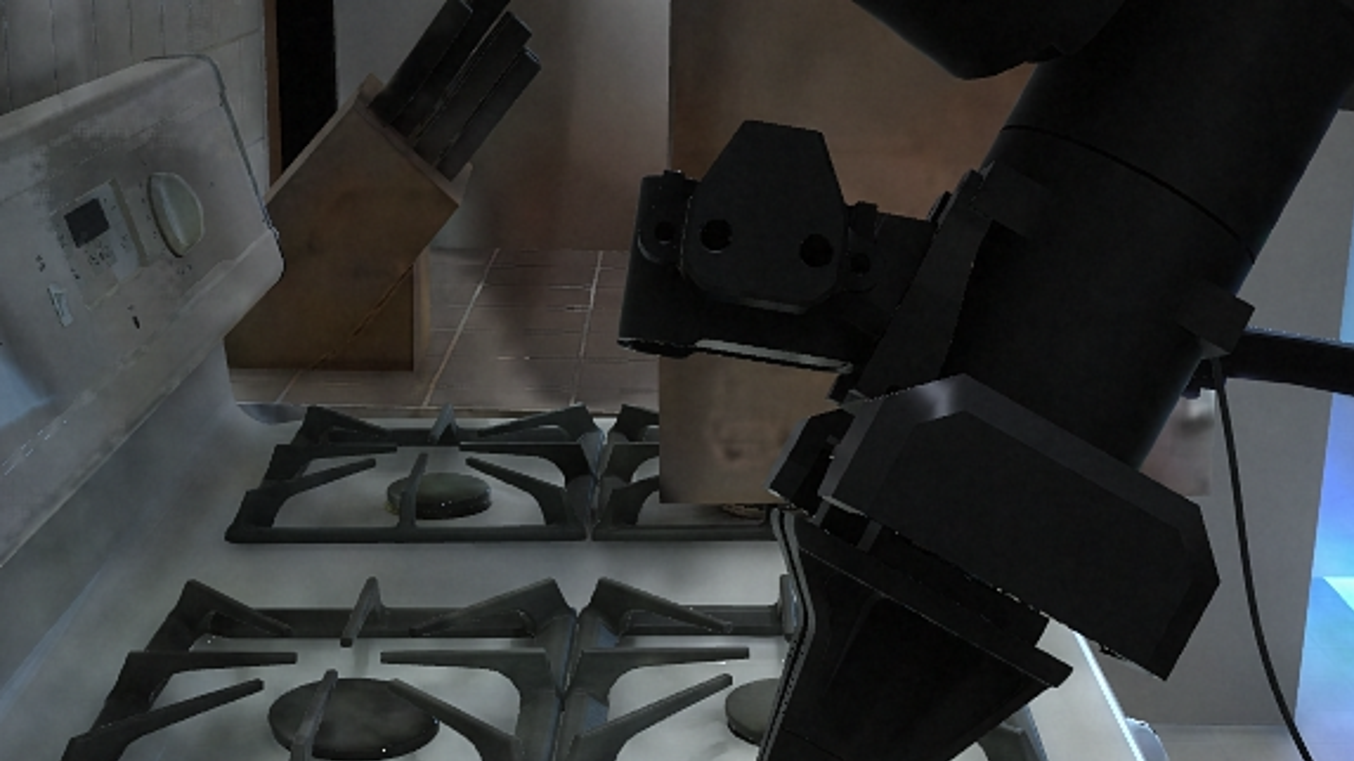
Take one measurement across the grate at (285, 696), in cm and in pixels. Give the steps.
Physical size: about 22.8 cm
Opposite edges: (106, 696), (564, 696)
Size in pixels = 564 - 106 = 458 px
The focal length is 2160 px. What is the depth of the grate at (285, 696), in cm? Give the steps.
Distance from the camera = focal length * physical size / size in pixels = 2160 * 22.8 / 458 = 107.5 cm
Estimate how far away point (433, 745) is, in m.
1.073
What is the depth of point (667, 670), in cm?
118.5
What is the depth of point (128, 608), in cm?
122.7
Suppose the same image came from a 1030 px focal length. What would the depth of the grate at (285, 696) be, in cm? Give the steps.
Distance from the camera = focal length * physical size / size in pixels = 1030 * 22.8 / 458 = 51.3 cm
